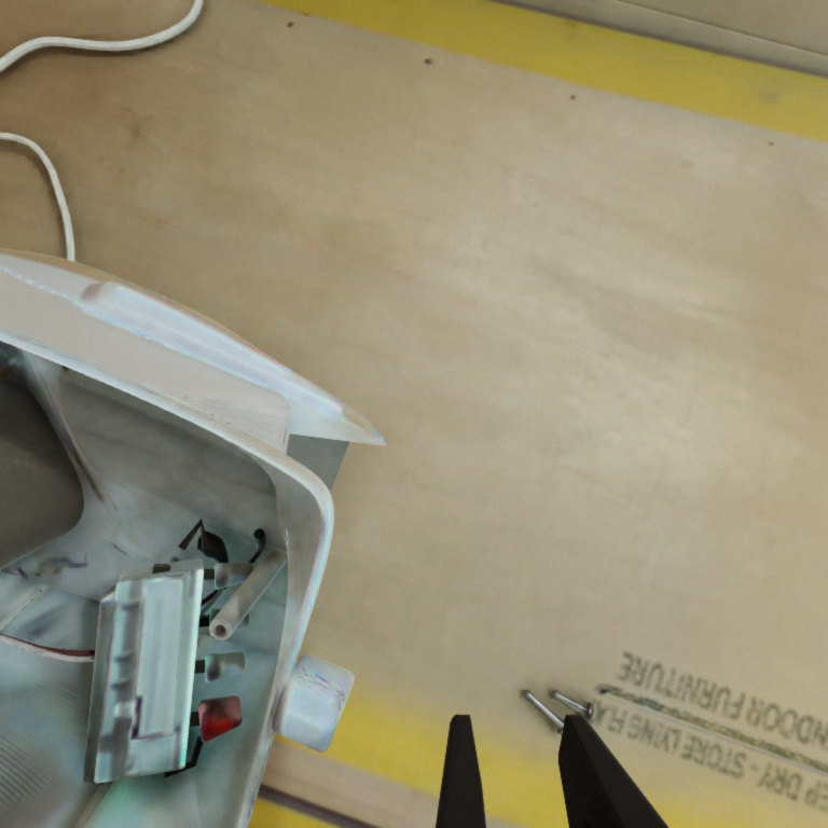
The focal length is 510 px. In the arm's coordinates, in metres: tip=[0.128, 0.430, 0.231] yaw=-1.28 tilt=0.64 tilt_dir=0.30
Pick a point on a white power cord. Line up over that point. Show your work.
White power cord: at (59, 196)
Going straight down, the gripper lands at: (456, 608)
Error right in the image ≈ -0.210 m
Error up in the image ≈ 0.210 m
Image right, in the arm's axes = (cos(yaw), sin(yaw)) = (cos(-1.28), sin(-1.28)) = (0.287, -0.958)
Image up, in the arm's axes = (-sin(yaw), cos(yaw)) = (0.958, 0.287)
Move = error right × image right + error up × image up = -0.210 × (0.287, -0.958) + 0.210 × (0.958, 0.287) = (0.141, 0.261) m
Goal = tip + move = (0.128, 0.430) + (0.141, 0.261) = (0.269, 0.691) m
Length of the move = √(0.141² + 0.261²) = 0.297 m
Lined up to begin with (within 0.02 m)? 0.297 ≥ 0.02, so no
